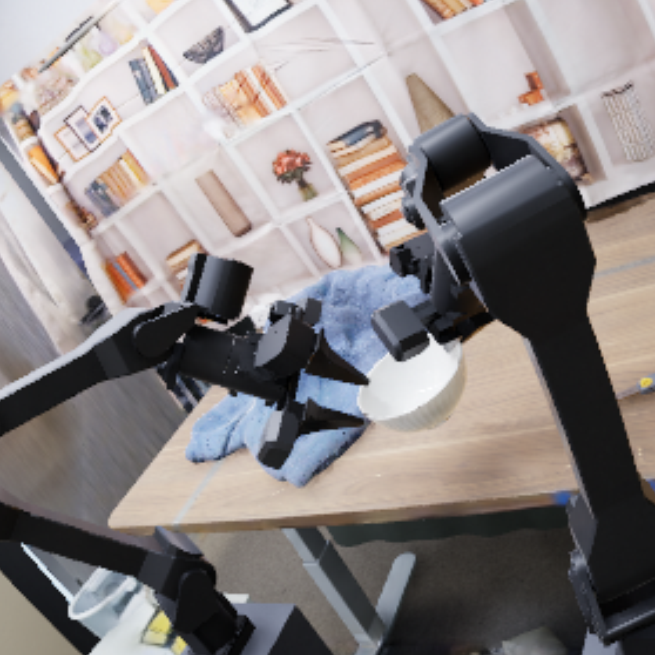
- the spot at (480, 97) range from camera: 122 centimetres
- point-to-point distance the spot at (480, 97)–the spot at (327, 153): 33 centimetres
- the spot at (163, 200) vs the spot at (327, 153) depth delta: 22 centimetres
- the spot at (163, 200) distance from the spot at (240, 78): 38 centimetres
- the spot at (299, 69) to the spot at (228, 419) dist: 68 centimetres
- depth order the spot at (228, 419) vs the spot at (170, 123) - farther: The spot at (170, 123)
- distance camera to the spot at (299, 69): 129 centimetres
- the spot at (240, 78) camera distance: 135 centimetres
